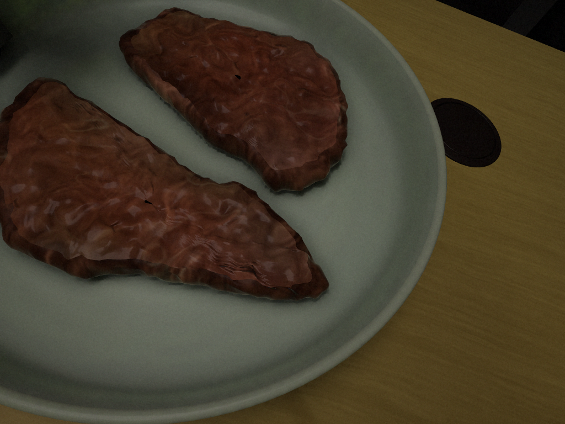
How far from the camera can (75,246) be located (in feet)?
0.437

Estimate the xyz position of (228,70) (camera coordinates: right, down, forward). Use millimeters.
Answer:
(-25, -64, 181)

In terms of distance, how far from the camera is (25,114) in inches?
6.11

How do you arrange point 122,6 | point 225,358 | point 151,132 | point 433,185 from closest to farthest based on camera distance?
point 225,358
point 433,185
point 151,132
point 122,6

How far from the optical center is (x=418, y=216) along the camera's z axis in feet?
0.505

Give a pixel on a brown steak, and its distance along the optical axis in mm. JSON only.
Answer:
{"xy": [216, 93], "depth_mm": 174}

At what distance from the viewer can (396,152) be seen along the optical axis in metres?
0.183

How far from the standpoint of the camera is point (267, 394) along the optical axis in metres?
0.108

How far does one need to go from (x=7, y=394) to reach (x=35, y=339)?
0.099 feet

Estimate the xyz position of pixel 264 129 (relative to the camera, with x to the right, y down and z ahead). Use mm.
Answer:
(-8, -35, 168)

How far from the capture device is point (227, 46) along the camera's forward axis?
0.190 metres

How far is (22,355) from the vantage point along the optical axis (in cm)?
12.1

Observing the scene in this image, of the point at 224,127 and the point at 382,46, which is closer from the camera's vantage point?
the point at 224,127

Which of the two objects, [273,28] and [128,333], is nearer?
[128,333]

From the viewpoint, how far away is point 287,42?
198 millimetres

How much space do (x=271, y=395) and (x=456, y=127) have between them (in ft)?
0.752

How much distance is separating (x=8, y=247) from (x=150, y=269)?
54 millimetres

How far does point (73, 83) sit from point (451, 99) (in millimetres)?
240
